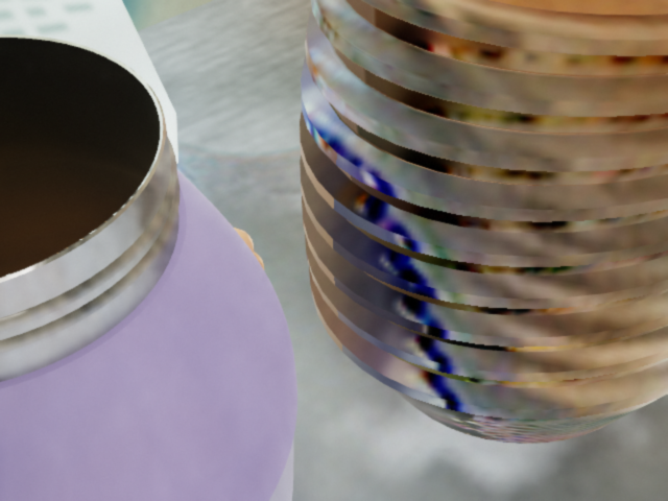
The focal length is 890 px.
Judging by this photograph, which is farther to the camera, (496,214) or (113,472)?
(496,214)

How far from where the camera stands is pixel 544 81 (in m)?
0.160

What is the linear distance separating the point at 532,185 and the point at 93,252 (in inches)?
3.45

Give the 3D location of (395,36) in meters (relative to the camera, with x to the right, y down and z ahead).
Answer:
(0.012, -0.041, 0.171)

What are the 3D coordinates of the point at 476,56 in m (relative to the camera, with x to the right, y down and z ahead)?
(0.026, -0.035, 0.162)

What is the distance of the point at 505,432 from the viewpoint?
0.782ft

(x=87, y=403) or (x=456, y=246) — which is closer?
(x=87, y=403)

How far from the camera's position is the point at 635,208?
0.568ft

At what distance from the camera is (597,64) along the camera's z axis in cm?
15.7

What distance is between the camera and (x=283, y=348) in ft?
0.578

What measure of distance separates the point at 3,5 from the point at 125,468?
6.68 inches

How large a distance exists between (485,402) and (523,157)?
73mm

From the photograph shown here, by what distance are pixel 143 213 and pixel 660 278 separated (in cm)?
11.2

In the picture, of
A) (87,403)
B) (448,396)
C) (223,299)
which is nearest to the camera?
(87,403)

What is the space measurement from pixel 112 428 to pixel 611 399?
0.414 feet

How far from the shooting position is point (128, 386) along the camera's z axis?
13.9cm

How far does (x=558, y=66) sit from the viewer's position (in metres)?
0.158

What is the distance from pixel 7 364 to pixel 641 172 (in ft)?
0.389

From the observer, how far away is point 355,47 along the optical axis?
17.4 cm

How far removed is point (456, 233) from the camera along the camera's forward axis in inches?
7.26

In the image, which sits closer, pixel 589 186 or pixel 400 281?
pixel 589 186

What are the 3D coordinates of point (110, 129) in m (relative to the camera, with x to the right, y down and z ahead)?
(-0.043, -0.023, 0.173)

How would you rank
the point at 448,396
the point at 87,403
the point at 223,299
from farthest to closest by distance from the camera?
the point at 448,396
the point at 223,299
the point at 87,403
